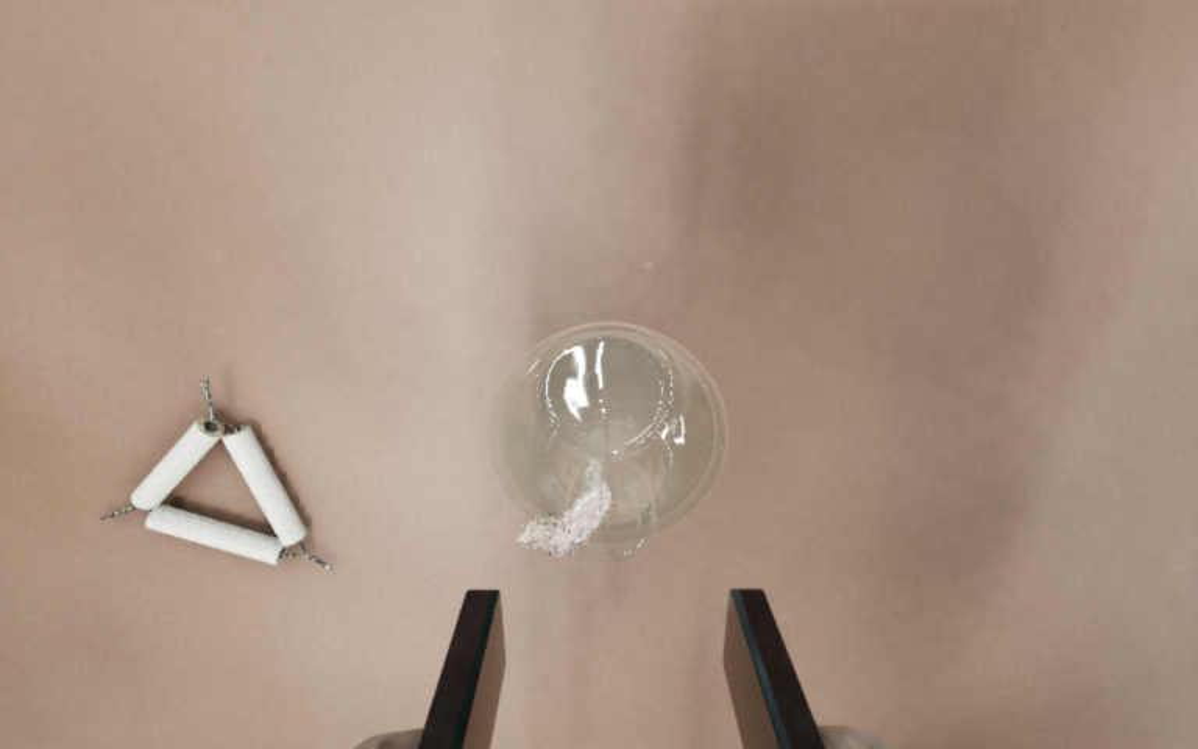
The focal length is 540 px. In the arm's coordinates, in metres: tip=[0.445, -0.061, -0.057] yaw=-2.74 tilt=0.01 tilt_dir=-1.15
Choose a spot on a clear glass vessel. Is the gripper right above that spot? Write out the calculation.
Clear glass vessel: at (632, 447)
Going straight down, the gripper lands at: (611, 555)
Error right in the picture: about 0.005 m
Error up in the picture: about 0.021 m
Picture right, in the arm's axes = (cos(yaw), sin(yaw)) = (cos(-2.74), sin(-2.74)) = (-0.920, -0.391)
Picture up, in the arm's axes = (-sin(yaw), cos(yaw)) = (0.391, -0.920)
Move = error right * picture right + error up * picture up = 0.005 * (-0.920, -0.391) + 0.021 * (0.391, -0.920) = (0.004, -0.021) m
Goal = tip + move = (0.445, -0.061) + (0.004, -0.021) = (0.449, -0.082) m
Distance to move = sqrt(0.004^2 + (-0.021)^2) = 0.021 m
Lined up (within 0.02 m)? 0.021 >= 0.02, so no
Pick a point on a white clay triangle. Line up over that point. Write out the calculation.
White clay triangle: at (283, 526)
Going straight down, the gripper lands at: (611, 555)
Error right in the picture: about -0.138 m
Error up in the picture: about -0.050 m, ignoring height (the point only appears above the landing spot because of the viewpoint)
Picture right, in the arm's axes = (cos(yaw), sin(yaw)) = (cos(-2.74), sin(-2.74)) = (-0.920, -0.391)
Picture up, in the arm's axes = (-sin(yaw), cos(yaw)) = (0.391, -0.920)
Move = error right * picture right + error up * picture up = -0.138 * (-0.920, -0.391) + (-0.050) * (0.391, -0.920) = (0.107, 0.100) m
Goal = tip + move = (0.445, -0.061) + (0.107, 0.100) = (0.552, 0.039) m
Distance to move = sqrt(0.107^2 + 0.100^2) = 0.146 m
Lined up before moving (within 0.02 m)? 0.146 >= 0.02, so no
